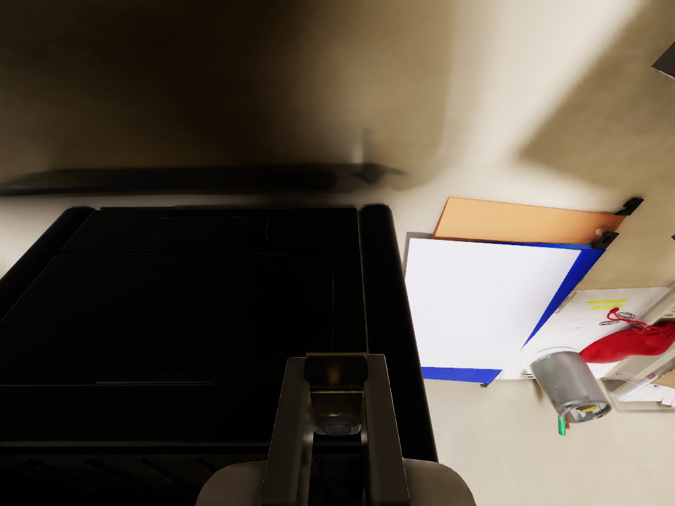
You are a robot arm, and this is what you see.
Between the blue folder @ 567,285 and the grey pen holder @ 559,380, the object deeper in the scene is the grey pen holder.
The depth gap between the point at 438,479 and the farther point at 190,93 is 22.4 cm.
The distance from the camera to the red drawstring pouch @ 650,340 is 51.1 cm.
